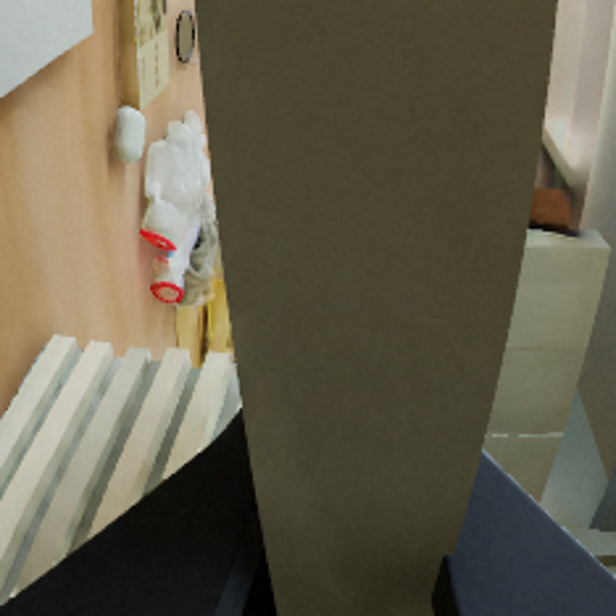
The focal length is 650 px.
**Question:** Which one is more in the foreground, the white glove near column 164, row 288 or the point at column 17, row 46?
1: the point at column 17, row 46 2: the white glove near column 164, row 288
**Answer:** 1

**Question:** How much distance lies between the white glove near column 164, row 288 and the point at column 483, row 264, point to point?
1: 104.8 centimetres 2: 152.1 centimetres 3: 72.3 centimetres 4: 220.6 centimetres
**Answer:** 3

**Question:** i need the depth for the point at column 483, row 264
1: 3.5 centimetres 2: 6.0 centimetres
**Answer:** 1

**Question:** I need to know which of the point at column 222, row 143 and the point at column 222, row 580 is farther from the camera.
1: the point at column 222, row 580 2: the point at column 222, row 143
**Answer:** 1

